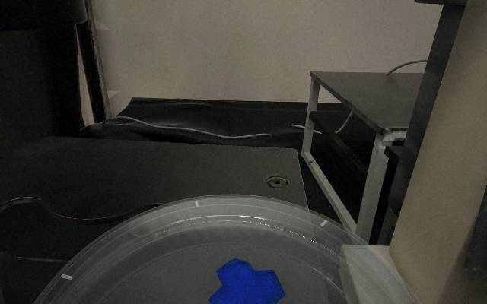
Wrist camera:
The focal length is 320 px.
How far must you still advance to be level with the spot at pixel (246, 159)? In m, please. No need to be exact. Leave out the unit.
0.10
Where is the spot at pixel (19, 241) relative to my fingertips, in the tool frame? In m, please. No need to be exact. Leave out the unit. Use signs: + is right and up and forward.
(-0.27, -0.16, +0.25)
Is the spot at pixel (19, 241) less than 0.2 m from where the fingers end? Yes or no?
no
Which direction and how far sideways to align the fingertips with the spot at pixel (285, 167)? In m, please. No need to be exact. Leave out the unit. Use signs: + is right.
+0.02
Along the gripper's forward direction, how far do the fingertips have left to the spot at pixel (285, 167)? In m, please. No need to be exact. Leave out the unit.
0.09
